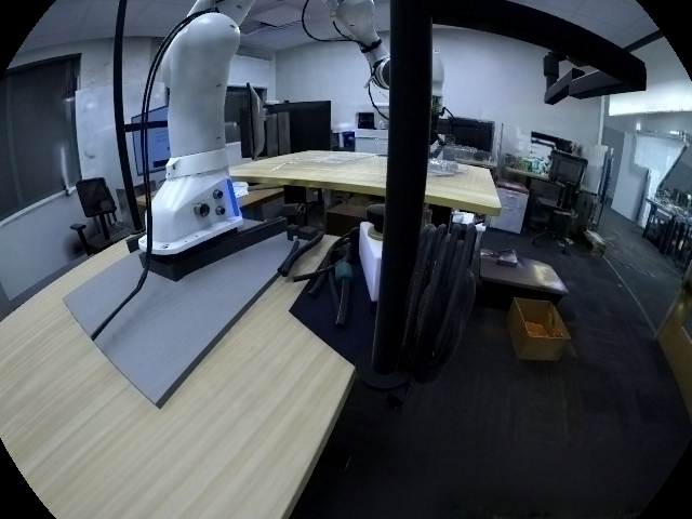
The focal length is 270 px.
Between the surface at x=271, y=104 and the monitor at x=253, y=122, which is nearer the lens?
I'd say the monitor at x=253, y=122.
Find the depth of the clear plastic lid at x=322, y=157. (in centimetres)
104.3cm.
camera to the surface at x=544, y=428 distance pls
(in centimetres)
78.6cm from the camera.
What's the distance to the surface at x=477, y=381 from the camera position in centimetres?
Roughly 108.8cm from the viewpoint.
